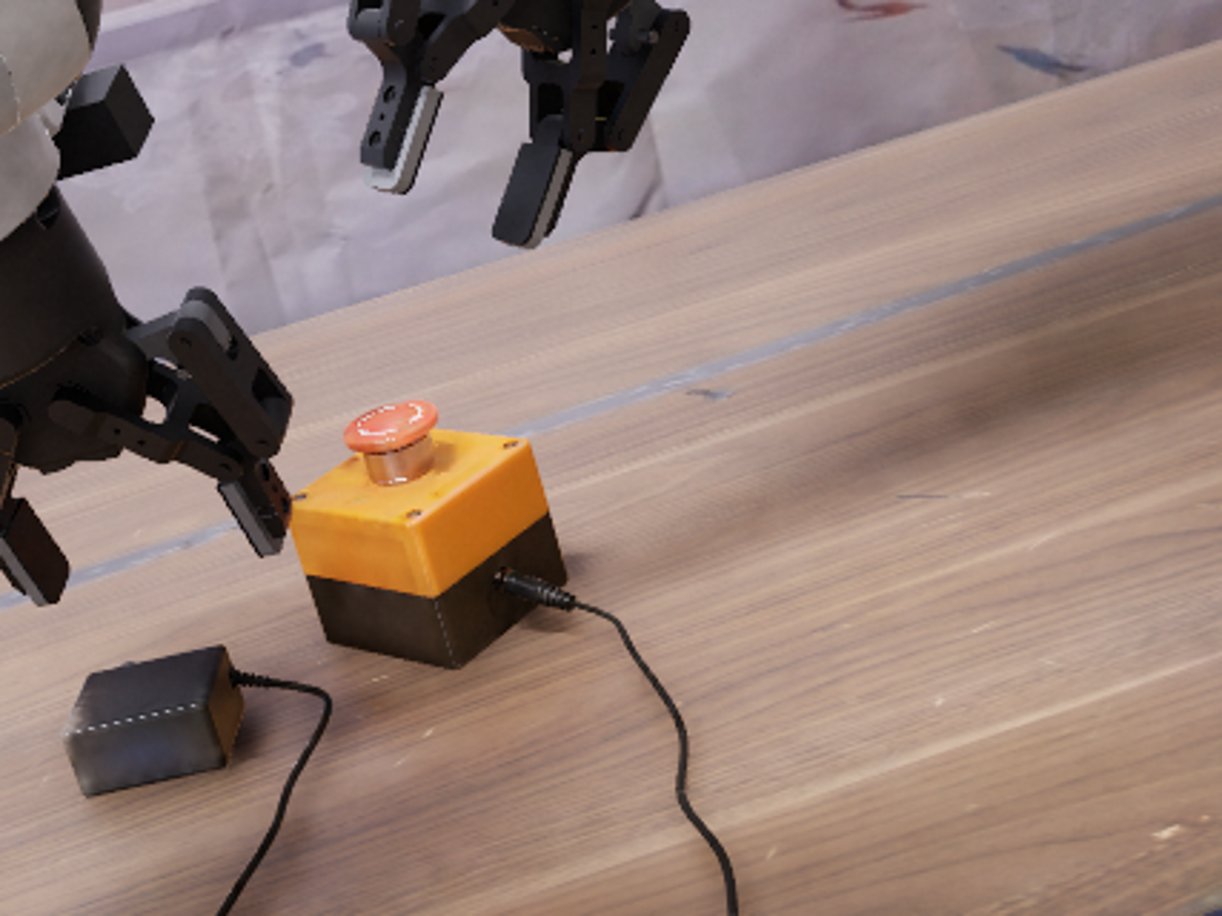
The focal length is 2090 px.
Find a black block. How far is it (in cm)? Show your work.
Location: (147, 737)
Edge pixels: (60, 740), (242, 701)
Apparent size = sqrt((242 - 60)^2 + (740 - 701)^2) = 186 px
True size: about 7.0 cm
Depth = focal length * true size / apparent size = 2090 * 7.0 / 186 = 78.7 cm
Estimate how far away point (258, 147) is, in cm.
120.4
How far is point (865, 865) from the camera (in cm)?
62.1
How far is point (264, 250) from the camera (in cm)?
122.9
